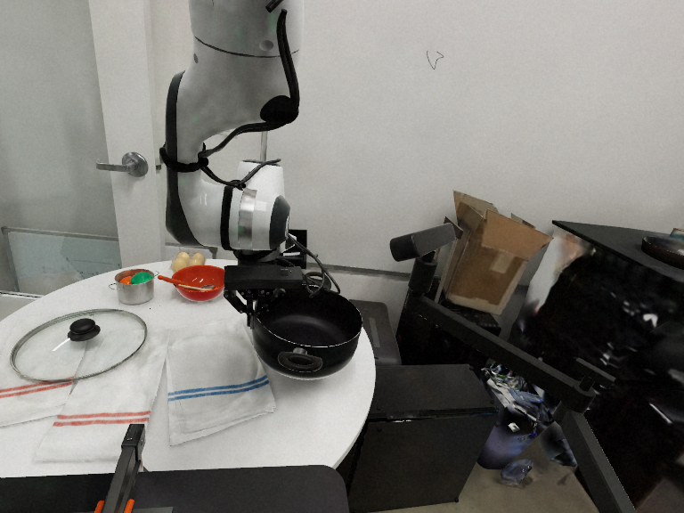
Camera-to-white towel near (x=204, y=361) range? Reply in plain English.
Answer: The white towel near (x=204, y=361) sits about 78cm away.
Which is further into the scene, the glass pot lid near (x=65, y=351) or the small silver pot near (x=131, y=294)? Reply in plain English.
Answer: It's the small silver pot.
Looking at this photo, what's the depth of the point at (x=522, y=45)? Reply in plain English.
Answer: About 133cm.
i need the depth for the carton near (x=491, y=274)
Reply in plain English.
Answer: That's 133cm.
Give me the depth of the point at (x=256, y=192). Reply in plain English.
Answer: I'd estimate 51cm.
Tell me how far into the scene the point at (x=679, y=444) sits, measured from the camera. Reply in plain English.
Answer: 109cm or so.
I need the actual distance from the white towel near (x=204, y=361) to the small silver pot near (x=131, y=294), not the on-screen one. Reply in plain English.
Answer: Looks like 31cm.
